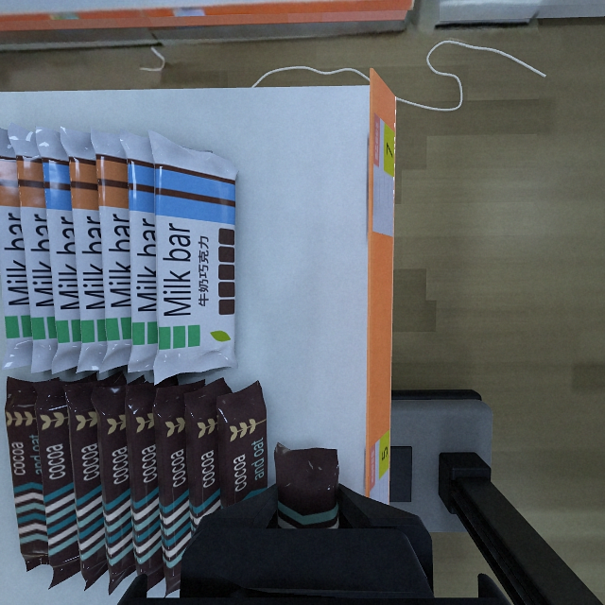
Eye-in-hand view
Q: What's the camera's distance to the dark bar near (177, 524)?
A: Approximately 192 millimetres.
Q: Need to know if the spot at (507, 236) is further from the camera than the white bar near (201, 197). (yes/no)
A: Yes.
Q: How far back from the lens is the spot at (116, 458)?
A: Approximately 189 millimetres.
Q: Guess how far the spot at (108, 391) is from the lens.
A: Approximately 195 millimetres.
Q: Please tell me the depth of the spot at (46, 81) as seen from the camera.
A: Approximately 1080 millimetres.
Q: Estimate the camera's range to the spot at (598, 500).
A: Approximately 1173 millimetres.
